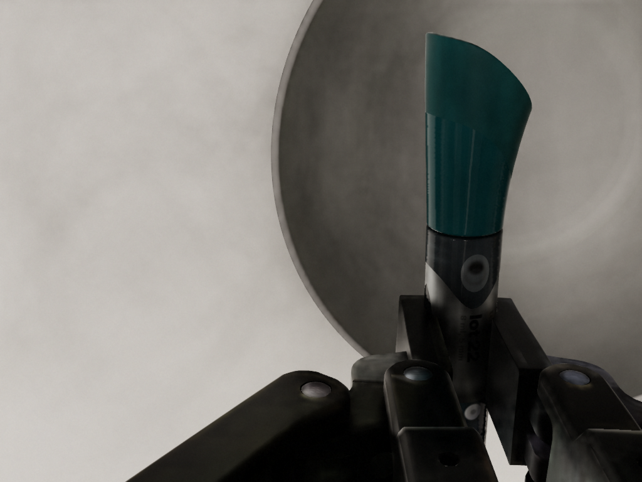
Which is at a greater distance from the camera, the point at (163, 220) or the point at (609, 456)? point at (163, 220)
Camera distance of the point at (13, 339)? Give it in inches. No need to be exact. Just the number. 12
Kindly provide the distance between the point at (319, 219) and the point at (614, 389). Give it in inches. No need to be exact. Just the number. 5
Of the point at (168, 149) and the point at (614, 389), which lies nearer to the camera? point at (614, 389)
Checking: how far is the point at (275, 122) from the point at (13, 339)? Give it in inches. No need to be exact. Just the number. 7
